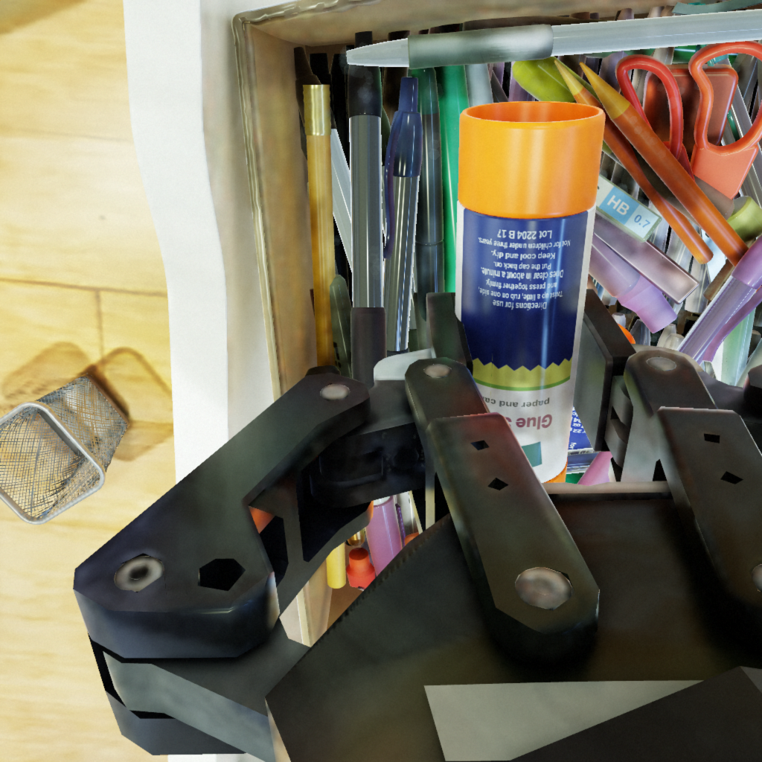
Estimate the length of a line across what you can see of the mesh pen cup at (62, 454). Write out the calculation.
Physical span ≈ 9.9 cm
Endpoints: (29, 401), (88, 496)
Apparent span = √((88 − 29)² + (496 − 401)²) = 112 px
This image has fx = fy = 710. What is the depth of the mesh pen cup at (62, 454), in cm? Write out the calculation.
Distance = focal length × physical span / apparent span = 710 × 9.9 / 112 = 62.8 cm
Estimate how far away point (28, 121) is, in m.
0.612
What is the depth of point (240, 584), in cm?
8.3
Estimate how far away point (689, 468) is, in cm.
9.3
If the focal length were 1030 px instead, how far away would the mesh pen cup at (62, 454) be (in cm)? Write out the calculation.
Distance = focal length × physical span / apparent span = 1030 × 9.9 / 112 = 91.0 cm
